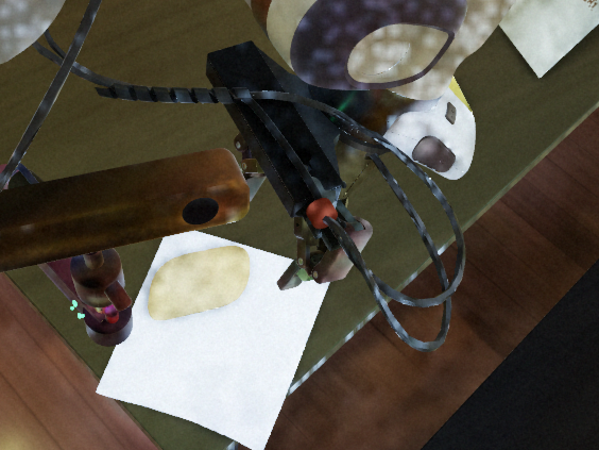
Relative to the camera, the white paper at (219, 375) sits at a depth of 28.7 in.
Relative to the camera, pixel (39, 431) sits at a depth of 56.0 in.
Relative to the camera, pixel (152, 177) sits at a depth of 16.7 in.
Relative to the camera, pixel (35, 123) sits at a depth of 14.7 in.
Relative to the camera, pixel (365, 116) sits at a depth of 21.8 in.
